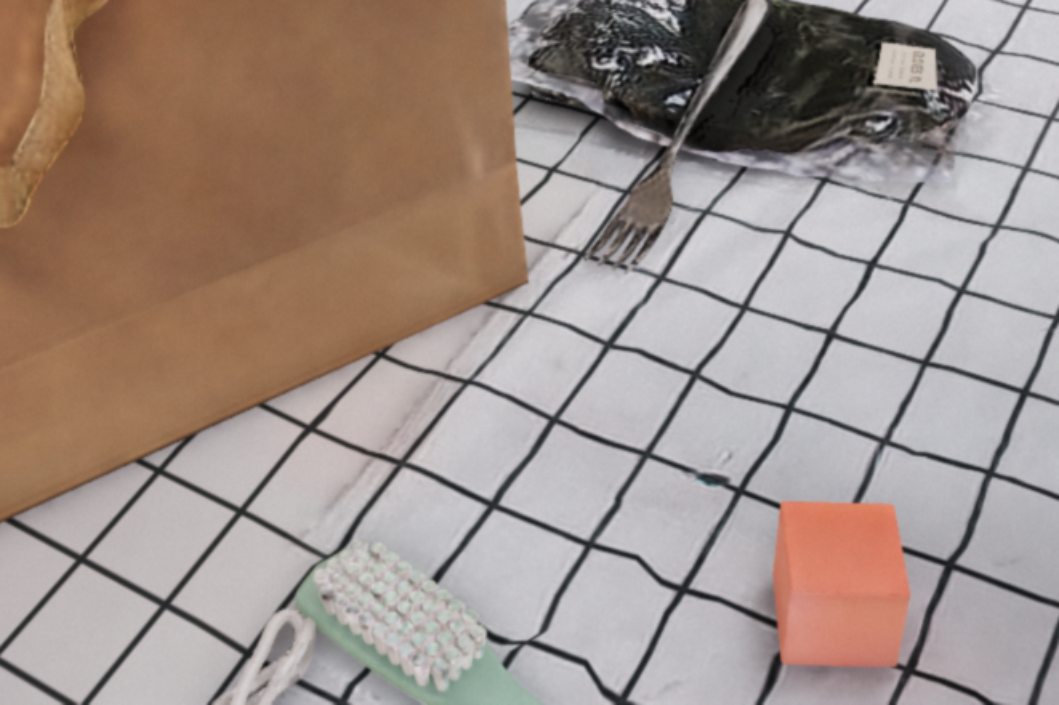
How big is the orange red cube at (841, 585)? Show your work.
Physical size ~ 5.1 cm
Opposite edges: (841, 503), (841, 666)
Apparent size = 666 - 503 = 163 px
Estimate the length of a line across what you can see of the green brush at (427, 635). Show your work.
Physical size ~ 3.3 cm
Opposite edges: (392, 684), (454, 599)
Apparent size = sqrt((454 - 392)**2 + (684 - 599)**2) = 105 px
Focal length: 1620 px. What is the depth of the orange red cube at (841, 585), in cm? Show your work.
Depth = focal length * physical size / apparent size = 1620 * 5.1 / 163 = 50.7 cm
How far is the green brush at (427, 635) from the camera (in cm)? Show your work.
Depth = focal length * physical size / apparent size = 1620 * 3.3 / 105 = 50.9 cm
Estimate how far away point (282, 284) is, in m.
0.612
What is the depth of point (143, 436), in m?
0.604
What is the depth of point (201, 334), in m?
0.601
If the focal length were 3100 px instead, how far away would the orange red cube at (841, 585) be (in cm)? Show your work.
Depth = focal length * physical size / apparent size = 3100 * 5.1 / 163 = 97.0 cm
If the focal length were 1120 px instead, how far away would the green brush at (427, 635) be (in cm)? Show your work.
Depth = focal length * physical size / apparent size = 1120 * 3.3 / 105 = 35.2 cm
